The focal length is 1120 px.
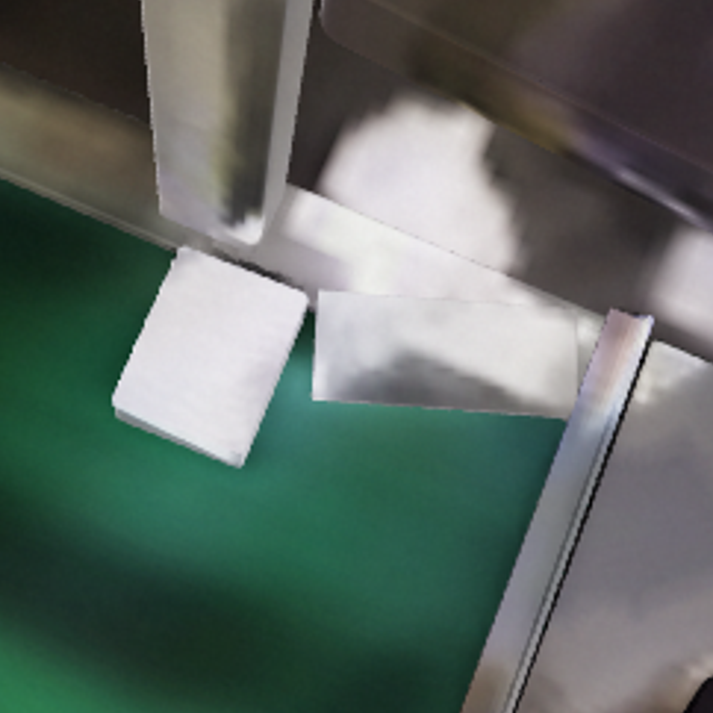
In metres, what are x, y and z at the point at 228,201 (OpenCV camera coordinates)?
(-0.067, -0.080, 0.586)

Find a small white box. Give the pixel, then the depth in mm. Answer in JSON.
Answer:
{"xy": [166, 387], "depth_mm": 579}

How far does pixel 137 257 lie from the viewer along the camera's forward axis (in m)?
0.635

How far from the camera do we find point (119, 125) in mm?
649

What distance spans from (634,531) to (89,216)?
34.7 centimetres

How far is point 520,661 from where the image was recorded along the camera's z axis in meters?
0.585

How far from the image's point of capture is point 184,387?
1.904 ft

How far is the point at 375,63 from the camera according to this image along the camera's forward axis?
2.251ft

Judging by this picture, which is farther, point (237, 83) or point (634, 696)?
point (634, 696)

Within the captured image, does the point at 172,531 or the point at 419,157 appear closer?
the point at 172,531

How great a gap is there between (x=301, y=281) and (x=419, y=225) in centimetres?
7.7

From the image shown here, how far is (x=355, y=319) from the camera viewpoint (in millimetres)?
630

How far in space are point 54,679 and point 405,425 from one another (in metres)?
0.234

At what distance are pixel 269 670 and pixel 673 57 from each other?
0.396 metres

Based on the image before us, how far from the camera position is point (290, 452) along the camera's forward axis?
614 millimetres

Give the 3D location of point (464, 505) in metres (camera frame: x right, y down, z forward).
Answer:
(0.058, 0.082, 0.619)

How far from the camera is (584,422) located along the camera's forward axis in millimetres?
629

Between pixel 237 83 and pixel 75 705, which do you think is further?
pixel 75 705
